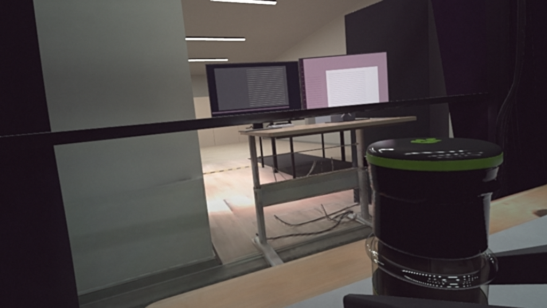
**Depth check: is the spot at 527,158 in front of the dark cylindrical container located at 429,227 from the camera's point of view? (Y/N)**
N.

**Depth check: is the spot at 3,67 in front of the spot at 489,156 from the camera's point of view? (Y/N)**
N.

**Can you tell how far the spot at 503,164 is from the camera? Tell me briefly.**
Around 3.9ft.

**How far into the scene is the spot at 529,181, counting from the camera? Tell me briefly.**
Approximately 4.3ft.

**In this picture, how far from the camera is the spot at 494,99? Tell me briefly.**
Somewhere near 4.1ft.

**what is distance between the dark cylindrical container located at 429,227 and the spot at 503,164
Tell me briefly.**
Approximately 4.7ft.

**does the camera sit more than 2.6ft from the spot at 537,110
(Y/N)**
Y.

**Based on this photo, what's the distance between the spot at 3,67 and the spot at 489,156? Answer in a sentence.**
I'd say 3.4ft.

